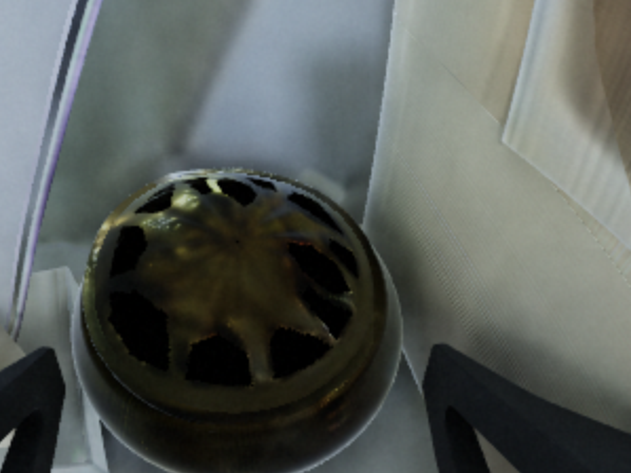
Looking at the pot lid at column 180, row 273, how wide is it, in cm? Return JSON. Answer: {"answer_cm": 7.5}
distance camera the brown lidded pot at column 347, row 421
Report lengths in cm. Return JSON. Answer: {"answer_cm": 10.7}
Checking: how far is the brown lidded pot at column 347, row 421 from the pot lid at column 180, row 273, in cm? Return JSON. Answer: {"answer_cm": 5.4}
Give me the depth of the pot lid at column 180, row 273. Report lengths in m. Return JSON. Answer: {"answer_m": 0.111}
